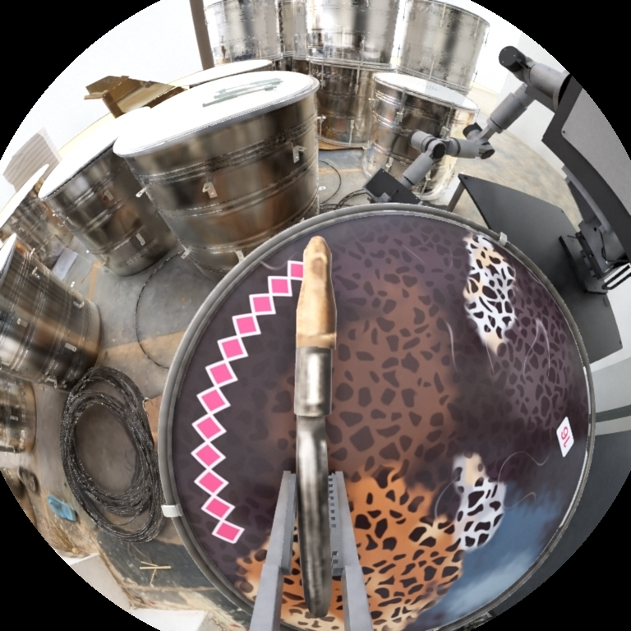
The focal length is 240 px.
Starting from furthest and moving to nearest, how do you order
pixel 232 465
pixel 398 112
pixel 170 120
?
pixel 398 112
pixel 170 120
pixel 232 465

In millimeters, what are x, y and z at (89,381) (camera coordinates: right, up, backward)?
(-775, -227, -553)

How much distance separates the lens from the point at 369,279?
0.179m

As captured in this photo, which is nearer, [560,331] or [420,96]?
[560,331]

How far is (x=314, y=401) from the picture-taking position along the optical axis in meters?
0.111

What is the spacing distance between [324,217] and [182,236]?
0.464 metres

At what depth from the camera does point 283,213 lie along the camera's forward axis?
50.6 cm

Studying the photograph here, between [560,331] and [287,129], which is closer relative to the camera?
[560,331]

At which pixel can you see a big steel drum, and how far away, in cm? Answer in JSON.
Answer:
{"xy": [275, 176], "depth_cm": 40.8}

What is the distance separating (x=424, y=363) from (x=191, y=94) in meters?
0.766

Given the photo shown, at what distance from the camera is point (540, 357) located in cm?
15.1

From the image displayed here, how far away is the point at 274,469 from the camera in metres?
0.126

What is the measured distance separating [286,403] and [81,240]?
905mm

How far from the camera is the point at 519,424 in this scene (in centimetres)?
13.0

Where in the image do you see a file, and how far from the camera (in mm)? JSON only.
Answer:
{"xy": [321, 343], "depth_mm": 120}

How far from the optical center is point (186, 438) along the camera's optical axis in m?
0.131

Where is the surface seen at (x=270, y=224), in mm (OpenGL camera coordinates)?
(-100, 203, -510)

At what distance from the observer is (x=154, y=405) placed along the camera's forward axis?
533 mm

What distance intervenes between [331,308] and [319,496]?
0.330 ft
